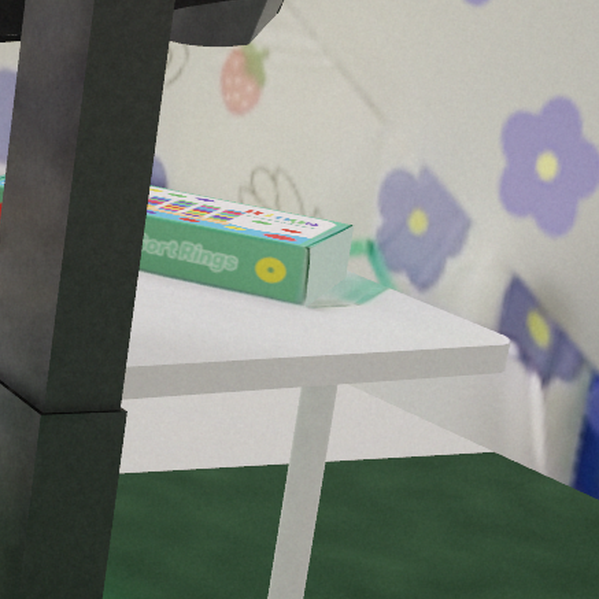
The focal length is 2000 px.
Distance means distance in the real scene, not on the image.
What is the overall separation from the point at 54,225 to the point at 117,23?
0.098 metres

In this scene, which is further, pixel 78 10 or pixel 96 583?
pixel 96 583

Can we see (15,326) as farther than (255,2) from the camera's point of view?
No

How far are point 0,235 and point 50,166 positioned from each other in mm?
62

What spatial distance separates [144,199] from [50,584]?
0.191 m

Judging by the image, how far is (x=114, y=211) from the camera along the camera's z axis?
3.014 ft

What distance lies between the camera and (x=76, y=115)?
899mm

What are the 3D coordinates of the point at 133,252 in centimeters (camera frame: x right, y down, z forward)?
(-7.7, -2.2, 93.0)

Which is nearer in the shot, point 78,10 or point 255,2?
point 78,10

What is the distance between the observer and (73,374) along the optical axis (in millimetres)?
931

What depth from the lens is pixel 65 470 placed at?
941 mm

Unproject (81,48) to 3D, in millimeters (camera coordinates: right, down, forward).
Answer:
(-97, -112, 894)

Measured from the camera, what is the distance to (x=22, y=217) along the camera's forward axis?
3.105ft

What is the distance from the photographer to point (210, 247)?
1.694 m

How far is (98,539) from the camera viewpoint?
0.962 meters

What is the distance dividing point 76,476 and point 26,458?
0.082ft

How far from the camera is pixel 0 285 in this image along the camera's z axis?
968 millimetres
